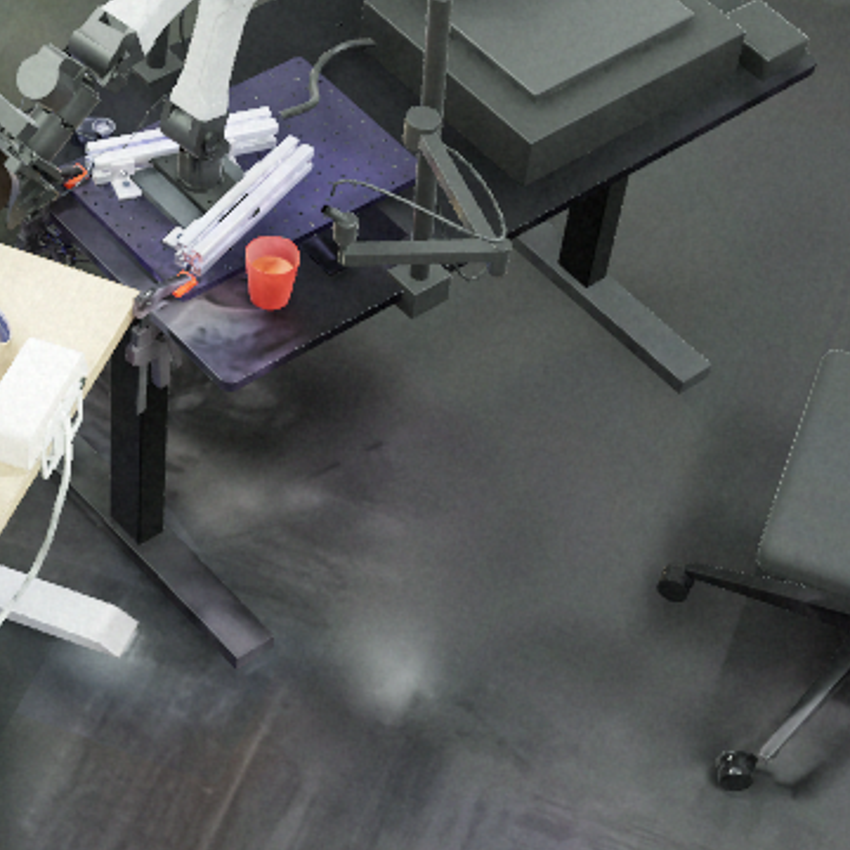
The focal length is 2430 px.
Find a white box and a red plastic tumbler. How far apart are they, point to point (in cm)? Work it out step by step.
White box: at (20, 390), depth ≈ 312.1 cm
Red plastic tumbler: at (263, 277), depth ≈ 331.9 cm
Difference across the image ≈ 33.5 cm
Depth difference = 331.9 - 312.1 = 19.8 cm
Distance = √(difference across the image² + depth difference²) = √(33.5² + 19.8²) = 38.9 cm
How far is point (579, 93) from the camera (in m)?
3.621
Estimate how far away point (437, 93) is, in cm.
307.0
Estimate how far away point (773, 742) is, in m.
3.830
